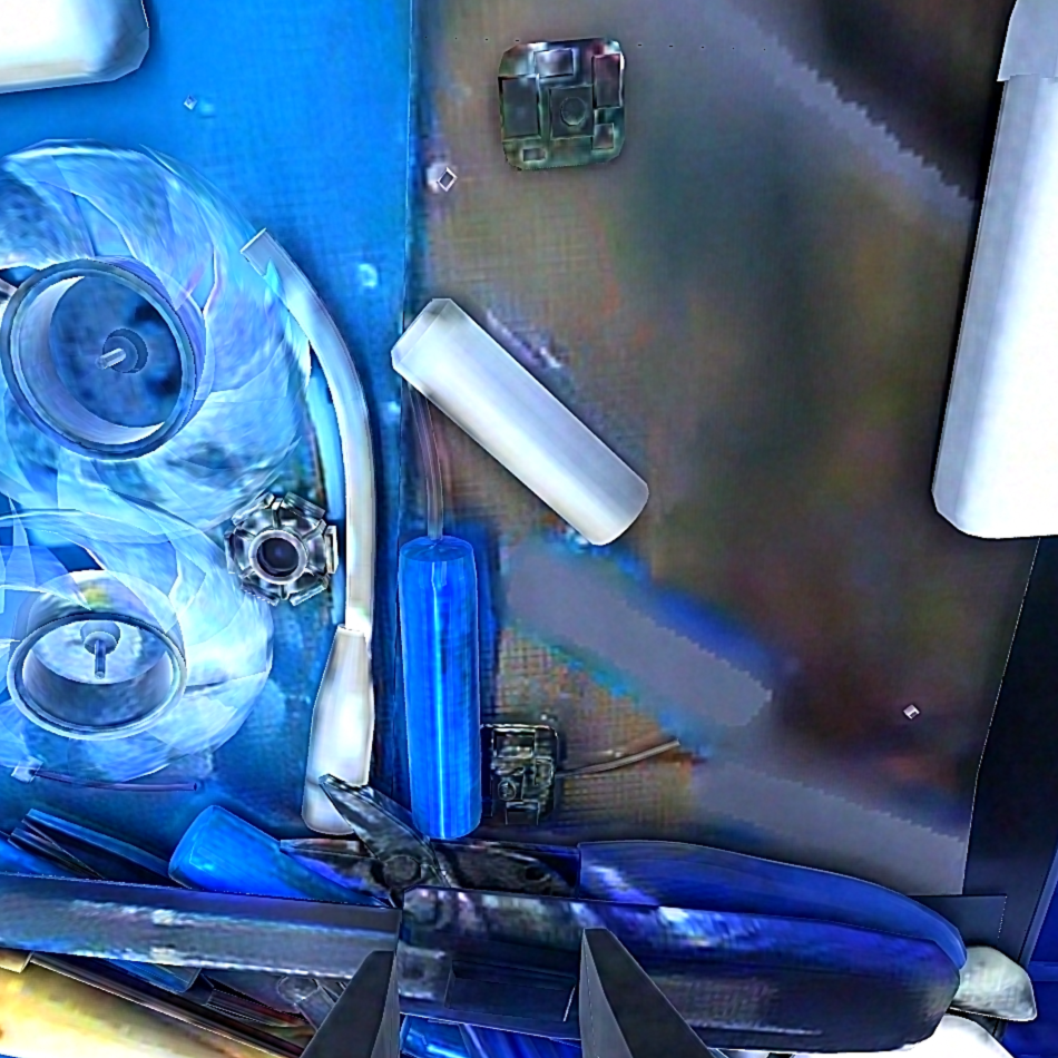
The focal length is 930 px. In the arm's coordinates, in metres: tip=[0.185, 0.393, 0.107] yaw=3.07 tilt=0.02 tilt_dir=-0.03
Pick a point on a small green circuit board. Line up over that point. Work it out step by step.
Small green circuit board: at (578, 85)
Going straight down, the gripper lands at: (485, 740)
Error right in the picture ≈ 0.013 m
Error up in the picture ≈ 0.099 m
Picture right, in the arm's axes = (cos(yaw), sin(yaw)) = (cos(3.07), sin(3.07)) = (-0.997, 0.072)
Picture up, in the arm's axes = (-sin(yaw), cos(yaw)) = (-0.072, -0.997)
Move = error right × picture right + error up × picture up = 0.013 × (-0.997, 0.072) + 0.099 × (-0.072, -0.997) = (-0.020, -0.098) m
New position = tip + move = (0.185, 0.393) + (-0.020, -0.098) = (0.165, 0.295) m
Length of the move = √((-0.020)² + (-0.098)²) = 0.100 m
Lined up already (within 0.02 m)? 0.100 ≥ 0.02, so no
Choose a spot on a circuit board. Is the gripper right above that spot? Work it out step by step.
Circuit board: at (507, 760)
Going straight down, the gripper lands at: (485, 740)
Error right in the picture ≈ 0.004 m
Error up in the picture ≈ -0.004 m
Picture right, in the arm's axes = (cos(yaw), sin(yaw)) = (cos(3.07), sin(3.07)) = (-0.997, 0.072)
Picture up, in the arm's axes = (-sin(yaw), cos(yaw)) = (-0.072, -0.997)
Move = error right × picture right + error up × picture up = 0.004 × (-0.997, 0.072) + (-0.004) × (-0.072, -0.997) = (-0.004, 0.004) m
New position = tip + move = (0.185, 0.393) + (-0.004, 0.004) = (0.181, 0.397) m
Length of the move = √((-0.004)² + 0.004²) = 0.006 m
Lined up (within 0.02 m)? 0.006 < 0.02, so yes
